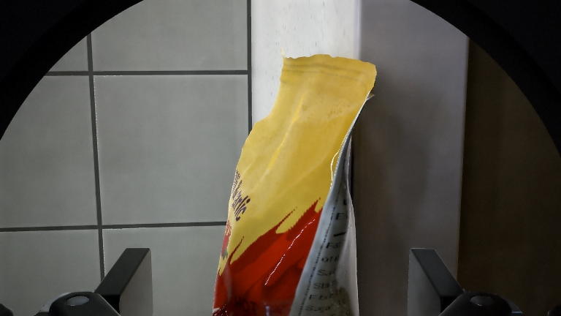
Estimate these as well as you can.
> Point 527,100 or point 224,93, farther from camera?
point 224,93
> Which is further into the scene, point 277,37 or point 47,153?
point 47,153
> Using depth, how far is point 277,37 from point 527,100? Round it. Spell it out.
twenty-five centimetres
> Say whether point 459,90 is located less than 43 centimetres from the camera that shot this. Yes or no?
yes
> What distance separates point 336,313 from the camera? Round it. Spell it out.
eighteen centimetres
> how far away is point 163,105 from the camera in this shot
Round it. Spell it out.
eighty-one centimetres
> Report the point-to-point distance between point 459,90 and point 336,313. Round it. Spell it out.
eight centimetres
